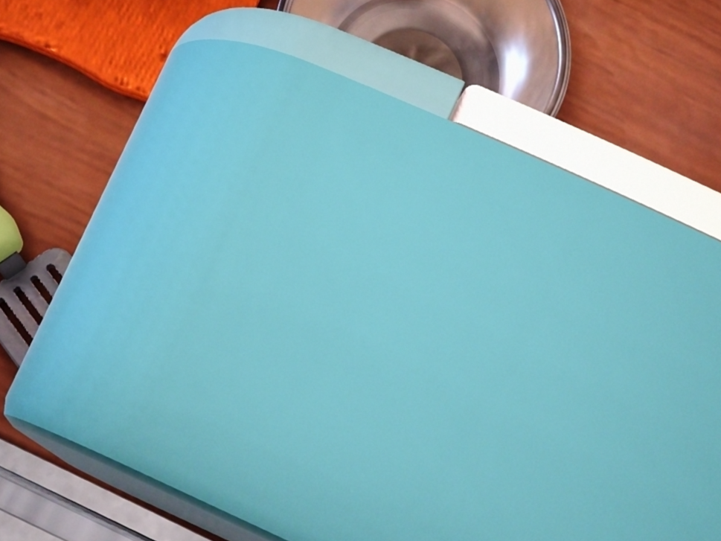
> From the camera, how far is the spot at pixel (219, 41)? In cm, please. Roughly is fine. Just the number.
25
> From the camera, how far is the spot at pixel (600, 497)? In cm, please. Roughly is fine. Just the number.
23
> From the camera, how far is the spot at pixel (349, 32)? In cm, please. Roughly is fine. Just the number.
41
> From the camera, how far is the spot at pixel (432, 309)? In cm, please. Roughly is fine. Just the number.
23
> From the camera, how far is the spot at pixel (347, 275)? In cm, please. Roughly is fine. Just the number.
23
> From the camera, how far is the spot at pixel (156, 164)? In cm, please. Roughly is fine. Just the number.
24
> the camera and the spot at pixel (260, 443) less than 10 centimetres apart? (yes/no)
no
